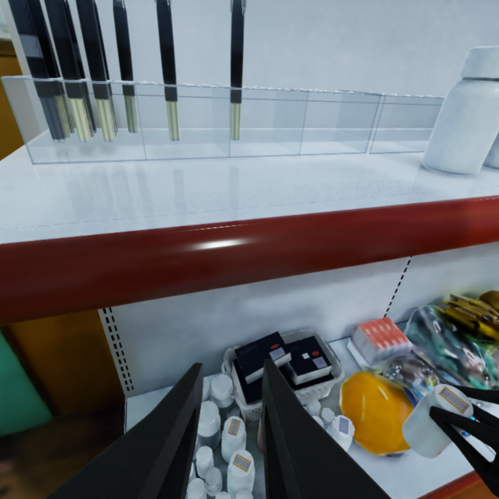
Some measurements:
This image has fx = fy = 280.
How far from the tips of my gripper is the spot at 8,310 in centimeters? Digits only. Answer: 9.6
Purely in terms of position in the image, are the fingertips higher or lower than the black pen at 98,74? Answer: lower
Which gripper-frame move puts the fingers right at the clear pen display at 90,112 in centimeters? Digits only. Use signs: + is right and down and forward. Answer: -10.7, -10.3, +13.5
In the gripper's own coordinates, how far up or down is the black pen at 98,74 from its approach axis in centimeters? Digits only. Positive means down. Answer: -12.8
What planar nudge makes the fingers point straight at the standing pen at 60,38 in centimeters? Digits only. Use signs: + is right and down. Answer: -11.7, -14.7
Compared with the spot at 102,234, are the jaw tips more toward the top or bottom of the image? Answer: bottom
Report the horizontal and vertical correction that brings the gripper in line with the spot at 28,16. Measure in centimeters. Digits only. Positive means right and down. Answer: -13.1, -15.6
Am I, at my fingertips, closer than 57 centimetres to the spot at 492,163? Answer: yes
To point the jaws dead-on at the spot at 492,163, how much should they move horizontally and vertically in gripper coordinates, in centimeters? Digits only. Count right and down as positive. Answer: +23.4, -6.6
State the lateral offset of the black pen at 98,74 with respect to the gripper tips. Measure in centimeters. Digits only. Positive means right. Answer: -10.0
